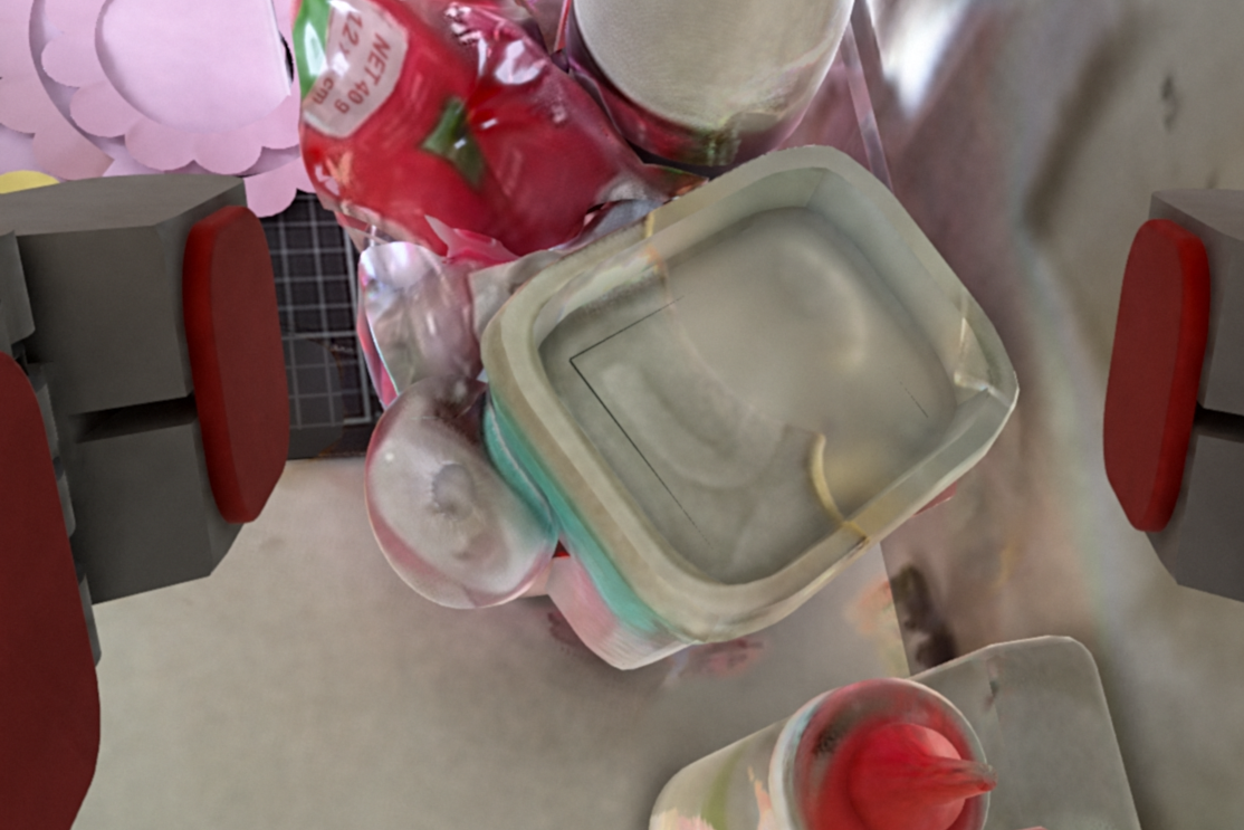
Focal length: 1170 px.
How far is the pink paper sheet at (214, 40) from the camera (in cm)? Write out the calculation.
Real size ~ 5.8 cm
Edges: (99, 62), (278, 28)
Size in the image = sqrt((278 - 99)**2 + (62 - 28)**2) = 182 px
Depth = focal length * real size / size in the image = 1170 * 5.8 / 182 = 37.3 cm
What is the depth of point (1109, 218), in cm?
27.7
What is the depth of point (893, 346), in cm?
29.9
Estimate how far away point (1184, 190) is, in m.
0.141
